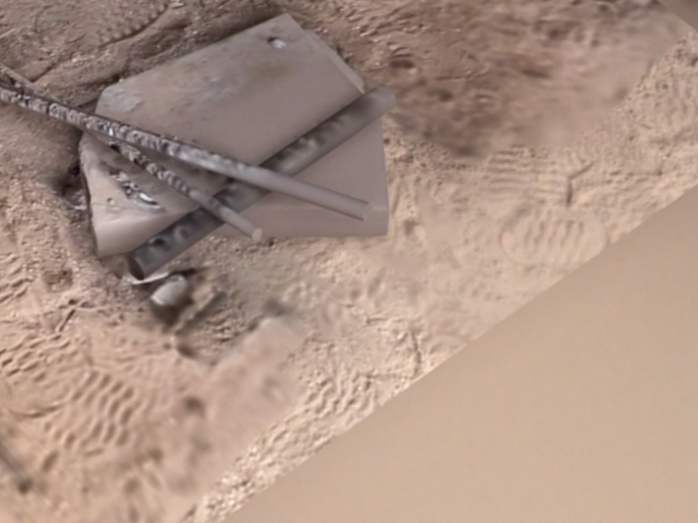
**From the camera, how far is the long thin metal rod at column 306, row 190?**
About 2.21m

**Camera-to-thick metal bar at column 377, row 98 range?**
About 2.38m

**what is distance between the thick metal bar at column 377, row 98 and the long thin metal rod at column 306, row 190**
About 0.22m

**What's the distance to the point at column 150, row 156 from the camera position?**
About 2.34m

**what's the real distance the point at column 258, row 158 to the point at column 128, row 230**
About 0.19m

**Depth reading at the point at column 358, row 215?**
About 2.19m

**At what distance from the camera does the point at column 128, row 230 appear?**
About 2.28m

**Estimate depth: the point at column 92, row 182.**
About 2.31m

